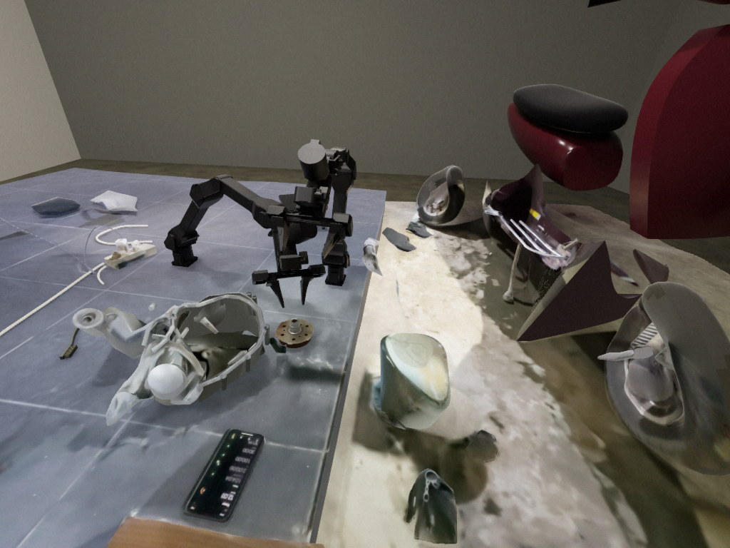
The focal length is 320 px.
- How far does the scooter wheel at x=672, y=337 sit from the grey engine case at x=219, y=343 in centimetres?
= 94.7
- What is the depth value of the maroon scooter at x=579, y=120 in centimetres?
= 122.2
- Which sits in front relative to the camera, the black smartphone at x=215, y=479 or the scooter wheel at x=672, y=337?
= black smartphone
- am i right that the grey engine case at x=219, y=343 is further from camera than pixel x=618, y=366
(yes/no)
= No
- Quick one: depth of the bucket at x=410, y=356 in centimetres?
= 78.5
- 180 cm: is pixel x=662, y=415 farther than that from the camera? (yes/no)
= No
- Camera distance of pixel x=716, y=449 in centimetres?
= 61.5
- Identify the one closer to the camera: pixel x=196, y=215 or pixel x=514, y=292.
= pixel x=196, y=215
